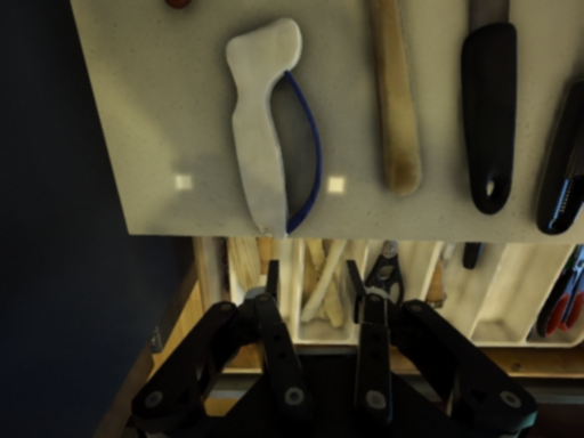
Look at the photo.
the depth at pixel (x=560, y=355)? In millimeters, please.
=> From the lens, pixel (x=560, y=355) is about 444 mm away.
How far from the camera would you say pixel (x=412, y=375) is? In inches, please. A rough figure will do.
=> Along the camera's viewing axis, pixel (x=412, y=375) is 16 in out.
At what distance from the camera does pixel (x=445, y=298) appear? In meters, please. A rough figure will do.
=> From the lens, pixel (x=445, y=298) is about 0.43 m away.
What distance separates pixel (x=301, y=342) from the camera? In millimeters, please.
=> The camera sees pixel (x=301, y=342) at a depth of 445 mm.
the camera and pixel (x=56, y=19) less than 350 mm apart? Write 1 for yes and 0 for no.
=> 1
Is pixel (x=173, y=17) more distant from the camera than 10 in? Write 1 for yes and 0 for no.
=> 0
